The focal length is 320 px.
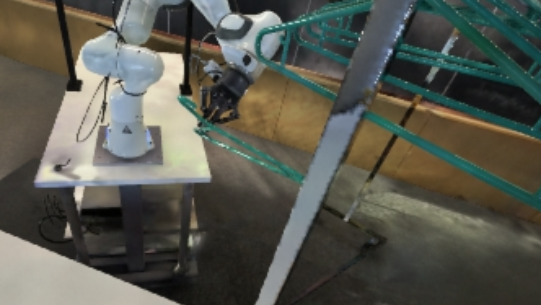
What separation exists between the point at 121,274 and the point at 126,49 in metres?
1.095

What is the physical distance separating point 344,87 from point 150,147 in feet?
3.457

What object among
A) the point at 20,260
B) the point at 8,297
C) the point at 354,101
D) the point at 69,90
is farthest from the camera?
the point at 69,90

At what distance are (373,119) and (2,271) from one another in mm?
938

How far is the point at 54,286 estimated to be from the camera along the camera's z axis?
2.349 feet

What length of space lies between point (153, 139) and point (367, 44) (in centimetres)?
115.2

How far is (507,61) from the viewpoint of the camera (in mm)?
265

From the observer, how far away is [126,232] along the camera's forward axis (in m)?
1.278

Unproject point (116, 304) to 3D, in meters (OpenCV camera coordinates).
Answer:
(-0.389, 0.381, 0.723)

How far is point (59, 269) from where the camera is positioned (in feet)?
2.467

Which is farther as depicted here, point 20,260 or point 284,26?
point 20,260

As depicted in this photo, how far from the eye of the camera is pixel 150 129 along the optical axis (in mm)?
1295

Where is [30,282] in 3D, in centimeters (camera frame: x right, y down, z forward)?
(-61.3, 33.1, 70.6)

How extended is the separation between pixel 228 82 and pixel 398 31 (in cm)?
60.1

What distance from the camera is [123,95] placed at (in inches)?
38.50

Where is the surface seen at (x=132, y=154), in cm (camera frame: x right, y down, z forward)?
(-51.4, 0.6, 110.7)

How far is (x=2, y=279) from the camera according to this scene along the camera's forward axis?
69.3 cm

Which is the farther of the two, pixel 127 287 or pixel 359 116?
pixel 127 287

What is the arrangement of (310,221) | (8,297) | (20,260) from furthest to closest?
1. (20,260)
2. (8,297)
3. (310,221)

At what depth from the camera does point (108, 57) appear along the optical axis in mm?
911

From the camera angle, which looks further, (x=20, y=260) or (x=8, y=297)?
(x=20, y=260)

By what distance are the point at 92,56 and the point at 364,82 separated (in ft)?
3.053

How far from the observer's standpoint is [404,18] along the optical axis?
0.218 metres
